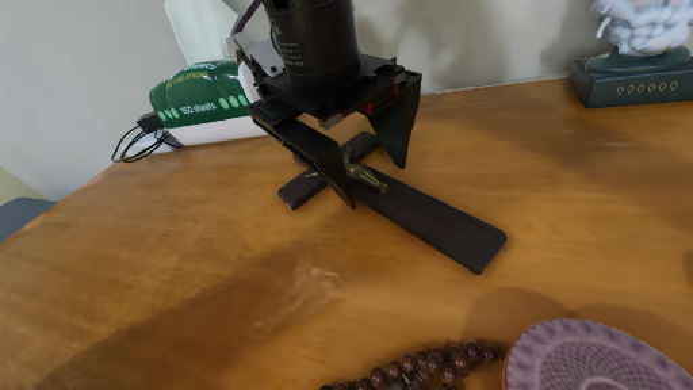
The distance between the lens and the dark wooden crucifix at (433, 220) is 20.5 cm.
The estimated depth of the spot at (280, 176) from the camera is 33.1 cm.
distance from the black power adapter at (146, 119) to the spot at (252, 137) is roughly 24.7 cm
The camera is separated from the spot at (620, 140) by 22.6 cm.
Of the black power adapter at (146, 119) and the brown bead rosary at (417, 364), the more remote from the camera is the black power adapter.
